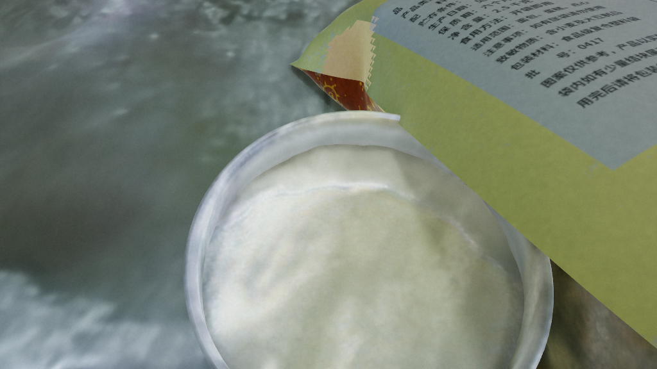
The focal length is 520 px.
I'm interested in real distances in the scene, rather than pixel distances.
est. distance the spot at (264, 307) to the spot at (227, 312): 0.6 inches
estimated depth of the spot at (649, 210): 5.8 inches
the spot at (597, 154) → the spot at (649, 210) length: 1.1 inches
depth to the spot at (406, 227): 10.1 inches
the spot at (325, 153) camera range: 10.9 inches
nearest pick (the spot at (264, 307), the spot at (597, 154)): the spot at (597, 154)
